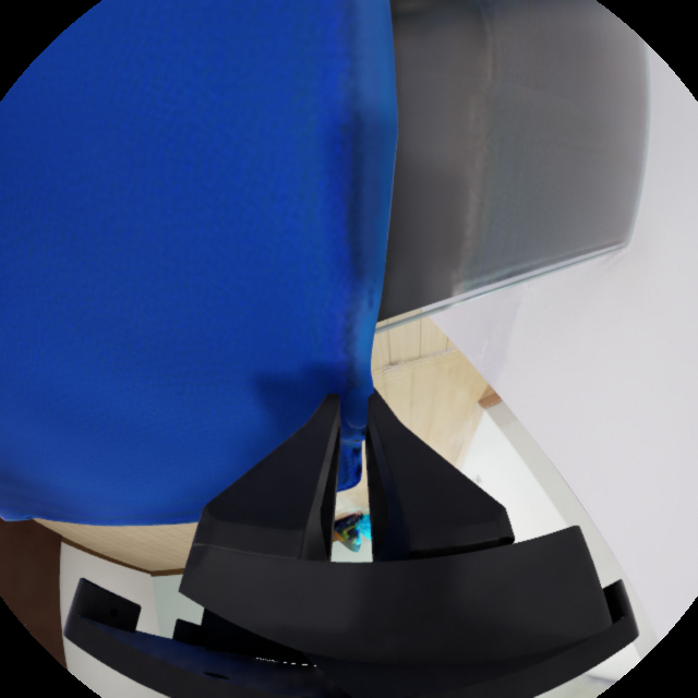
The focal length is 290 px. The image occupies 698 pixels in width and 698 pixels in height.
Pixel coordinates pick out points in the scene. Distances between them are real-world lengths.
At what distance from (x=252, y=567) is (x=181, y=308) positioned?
0.238 feet

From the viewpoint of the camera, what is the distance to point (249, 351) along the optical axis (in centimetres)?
9.3

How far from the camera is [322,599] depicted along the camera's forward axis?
0.031 meters

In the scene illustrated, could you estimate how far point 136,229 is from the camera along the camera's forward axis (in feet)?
0.194

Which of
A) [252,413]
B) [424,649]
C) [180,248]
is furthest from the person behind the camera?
[252,413]

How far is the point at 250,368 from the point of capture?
98 millimetres

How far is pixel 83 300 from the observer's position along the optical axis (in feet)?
0.210

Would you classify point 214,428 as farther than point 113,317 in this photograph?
Yes

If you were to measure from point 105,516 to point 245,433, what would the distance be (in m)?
0.143

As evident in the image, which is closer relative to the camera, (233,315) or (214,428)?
(233,315)

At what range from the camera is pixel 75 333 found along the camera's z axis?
0.068 meters

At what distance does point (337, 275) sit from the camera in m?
0.080

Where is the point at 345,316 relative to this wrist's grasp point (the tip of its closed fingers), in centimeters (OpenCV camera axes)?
(-0.3, -2.9, -2.9)

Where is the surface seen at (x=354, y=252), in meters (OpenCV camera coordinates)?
(0.002, -0.026, 0.077)

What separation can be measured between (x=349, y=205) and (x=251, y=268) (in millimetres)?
31

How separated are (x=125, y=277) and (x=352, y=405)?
84 millimetres

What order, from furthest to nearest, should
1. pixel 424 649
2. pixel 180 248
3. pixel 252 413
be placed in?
pixel 252 413, pixel 180 248, pixel 424 649

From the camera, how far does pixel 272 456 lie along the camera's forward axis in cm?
6.1

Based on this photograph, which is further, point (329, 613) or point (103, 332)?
point (103, 332)

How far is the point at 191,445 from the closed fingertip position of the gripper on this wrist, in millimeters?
78

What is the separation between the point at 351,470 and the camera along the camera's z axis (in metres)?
0.152

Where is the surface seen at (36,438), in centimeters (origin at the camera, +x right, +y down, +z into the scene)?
(-15.0, 4.3, 7.9)

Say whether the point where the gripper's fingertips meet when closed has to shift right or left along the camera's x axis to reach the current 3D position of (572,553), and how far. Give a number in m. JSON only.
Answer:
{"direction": "right", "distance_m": 0.036}

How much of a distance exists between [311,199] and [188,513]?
0.608 ft

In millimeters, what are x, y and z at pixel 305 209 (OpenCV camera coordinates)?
(-11, -35, 68)

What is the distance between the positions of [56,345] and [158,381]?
0.142 ft

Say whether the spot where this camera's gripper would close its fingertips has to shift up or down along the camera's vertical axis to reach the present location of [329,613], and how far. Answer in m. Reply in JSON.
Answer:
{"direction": "down", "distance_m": 0.018}
